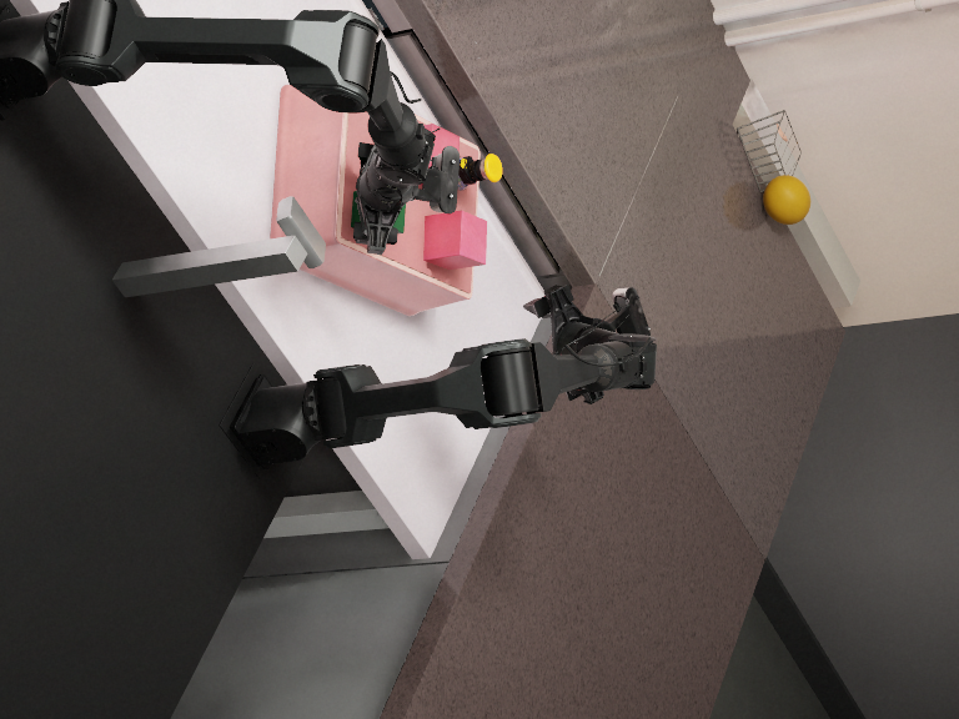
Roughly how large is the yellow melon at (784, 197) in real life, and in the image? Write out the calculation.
Actual size ≈ 7.8 cm
Opposite edges: (769, 182), (804, 217)
Size in the image = √((804 − 769)² + (217 − 182)²) = 49 px
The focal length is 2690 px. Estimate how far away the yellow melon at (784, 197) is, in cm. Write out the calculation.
Depth = focal length × actual size / size in the image = 2690 × 7.8 / 49 = 428.2 cm
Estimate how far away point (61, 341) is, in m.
3.088
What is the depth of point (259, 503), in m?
3.352
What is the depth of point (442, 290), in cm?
355.3
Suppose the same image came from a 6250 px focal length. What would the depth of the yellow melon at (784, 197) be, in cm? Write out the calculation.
Depth = focal length × actual size / size in the image = 6250 × 7.8 / 49 = 994.9 cm
